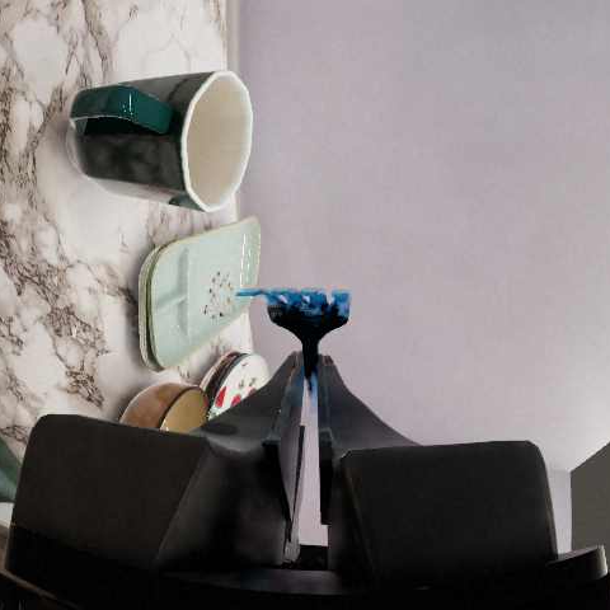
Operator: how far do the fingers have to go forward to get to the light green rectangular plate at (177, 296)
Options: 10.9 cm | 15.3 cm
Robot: 15.3 cm
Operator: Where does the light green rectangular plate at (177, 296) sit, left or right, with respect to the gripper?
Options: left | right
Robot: left
